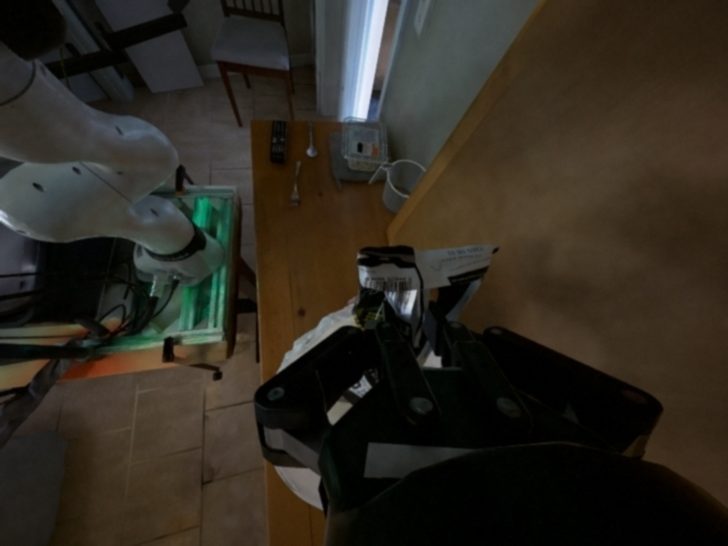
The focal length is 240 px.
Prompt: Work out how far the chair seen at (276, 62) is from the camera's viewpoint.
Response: roughly 149.8 cm

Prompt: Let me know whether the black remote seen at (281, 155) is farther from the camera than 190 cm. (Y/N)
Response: N

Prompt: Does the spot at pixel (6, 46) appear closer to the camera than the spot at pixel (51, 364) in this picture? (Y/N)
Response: Y

